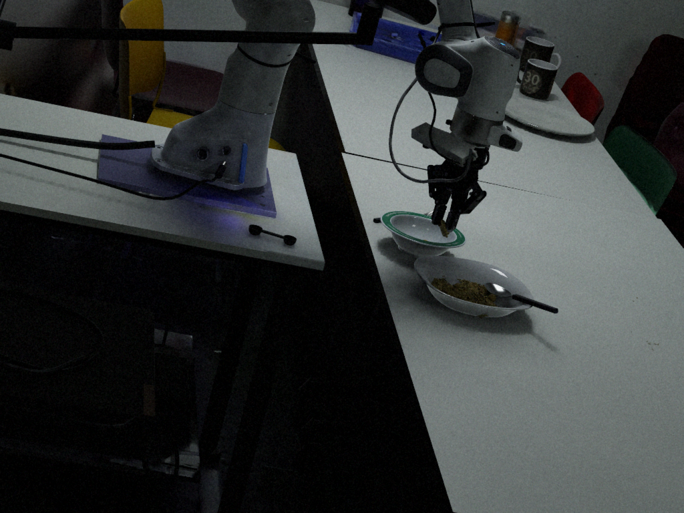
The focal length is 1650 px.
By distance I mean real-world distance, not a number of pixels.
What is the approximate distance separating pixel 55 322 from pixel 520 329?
954 millimetres

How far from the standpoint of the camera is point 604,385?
275.0 cm

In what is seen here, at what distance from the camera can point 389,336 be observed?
4.542 metres

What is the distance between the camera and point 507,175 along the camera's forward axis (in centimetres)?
375.5

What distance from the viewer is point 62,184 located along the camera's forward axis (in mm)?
2924

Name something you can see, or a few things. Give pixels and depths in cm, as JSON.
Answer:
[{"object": "white plate", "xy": [522, 110], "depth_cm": 431.3}, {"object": "black mug", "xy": [534, 76], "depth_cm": 446.9}, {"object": "spoon", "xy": [502, 292], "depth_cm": 298.2}, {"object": "white bowl", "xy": [489, 274], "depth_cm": 301.9}]

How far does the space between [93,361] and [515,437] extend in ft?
3.259

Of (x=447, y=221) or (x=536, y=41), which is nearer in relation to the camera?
(x=447, y=221)

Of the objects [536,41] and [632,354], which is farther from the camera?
[536,41]

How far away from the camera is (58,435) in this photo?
9.796 feet

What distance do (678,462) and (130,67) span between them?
218.9cm

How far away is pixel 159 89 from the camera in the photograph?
448.3 cm

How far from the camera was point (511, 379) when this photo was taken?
2674mm

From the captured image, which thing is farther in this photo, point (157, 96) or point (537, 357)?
point (157, 96)

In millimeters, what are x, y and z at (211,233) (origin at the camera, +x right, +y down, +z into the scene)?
(-228, -40, 2884)

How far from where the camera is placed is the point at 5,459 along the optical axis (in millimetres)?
3155

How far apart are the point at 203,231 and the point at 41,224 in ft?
0.920

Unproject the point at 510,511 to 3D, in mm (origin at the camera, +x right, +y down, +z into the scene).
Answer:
(230, 348, 2252)
